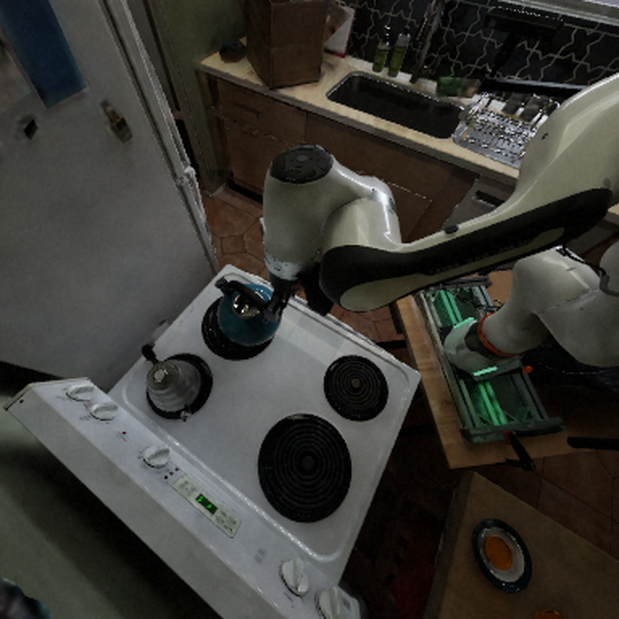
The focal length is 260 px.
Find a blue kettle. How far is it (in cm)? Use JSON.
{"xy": [228, 318], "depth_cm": 74.7}
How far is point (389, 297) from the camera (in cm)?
29.0
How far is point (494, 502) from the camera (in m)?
0.651
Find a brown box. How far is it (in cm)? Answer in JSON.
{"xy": [268, 29], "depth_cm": 126.9}
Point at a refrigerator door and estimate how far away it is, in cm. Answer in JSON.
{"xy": [189, 171], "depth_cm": 89.9}
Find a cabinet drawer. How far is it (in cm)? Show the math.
Pixel: (250, 107)
Edge pixels: (254, 128), (267, 95)
Size in the image = sqrt((267 - 254)^2 + (128 - 95)^2) = 35 px
Actual size: about 22.0 cm
Distance = focal length * actual size / size in the image = 260 * 22.0 / 35 = 163.4 cm
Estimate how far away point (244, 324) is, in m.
0.736
